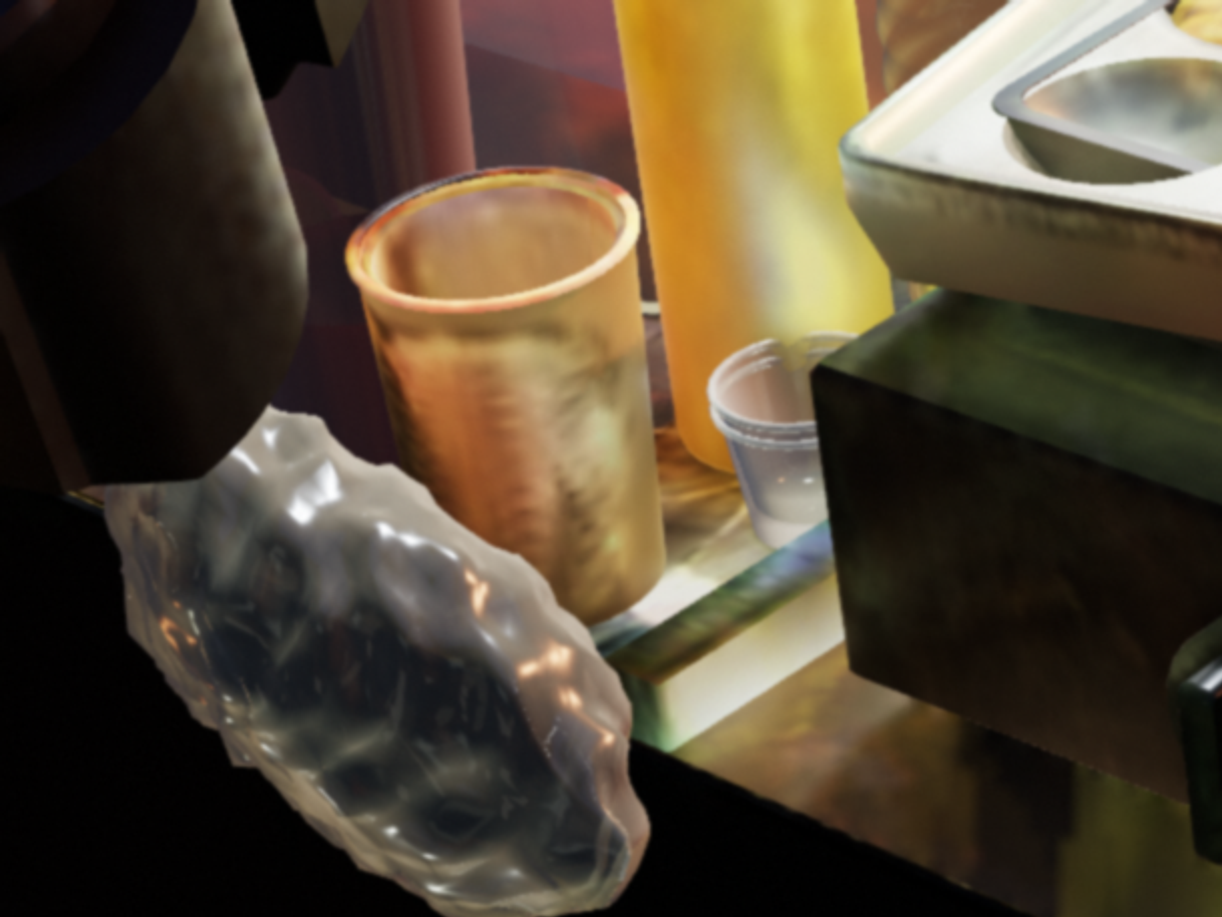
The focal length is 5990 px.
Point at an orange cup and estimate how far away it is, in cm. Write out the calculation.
Position in the image: (490, 334)
Edge pixels: (387, 409), (649, 389)
Apparent size = sqrt((649 - 387)^2 + (409 - 389)^2) = 263 px
Actual size: about 6.5 cm
Depth = focal length * actual size / apparent size = 5990 * 6.5 / 263 = 148.0 cm
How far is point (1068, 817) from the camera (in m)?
1.39
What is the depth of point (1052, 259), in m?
1.33
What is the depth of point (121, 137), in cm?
91.1
